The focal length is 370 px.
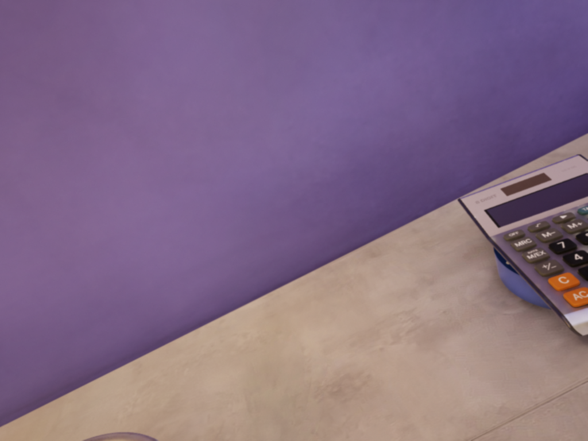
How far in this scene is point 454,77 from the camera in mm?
384

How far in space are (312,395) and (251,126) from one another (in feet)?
0.787

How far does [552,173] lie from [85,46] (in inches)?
15.44

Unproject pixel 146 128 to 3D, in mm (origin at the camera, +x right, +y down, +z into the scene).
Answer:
(-132, -82, 330)

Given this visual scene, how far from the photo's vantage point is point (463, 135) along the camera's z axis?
0.412m

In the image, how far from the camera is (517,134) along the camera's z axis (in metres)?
0.429

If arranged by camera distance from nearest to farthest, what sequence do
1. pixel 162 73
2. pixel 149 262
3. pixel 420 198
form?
pixel 162 73, pixel 149 262, pixel 420 198

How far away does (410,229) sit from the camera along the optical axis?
15.71 inches

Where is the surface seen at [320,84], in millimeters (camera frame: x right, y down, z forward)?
(26, -131, 353)

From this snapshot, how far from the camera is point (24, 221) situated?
1.098 ft

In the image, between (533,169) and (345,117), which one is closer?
(345,117)

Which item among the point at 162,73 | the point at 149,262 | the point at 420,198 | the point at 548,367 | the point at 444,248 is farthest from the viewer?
the point at 420,198

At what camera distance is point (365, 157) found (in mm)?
393

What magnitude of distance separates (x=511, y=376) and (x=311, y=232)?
0.760 ft

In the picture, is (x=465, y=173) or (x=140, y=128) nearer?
(x=140, y=128)

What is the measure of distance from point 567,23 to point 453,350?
0.375 metres

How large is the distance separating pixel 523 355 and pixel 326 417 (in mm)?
137

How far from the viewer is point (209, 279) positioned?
40.2 cm

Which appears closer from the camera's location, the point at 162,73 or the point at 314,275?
the point at 162,73

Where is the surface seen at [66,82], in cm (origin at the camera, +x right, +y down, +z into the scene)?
(-18.7, -11.4, 30.3)

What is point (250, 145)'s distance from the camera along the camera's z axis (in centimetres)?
35.9

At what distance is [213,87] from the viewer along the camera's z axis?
1.087ft

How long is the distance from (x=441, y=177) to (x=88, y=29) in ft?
1.227
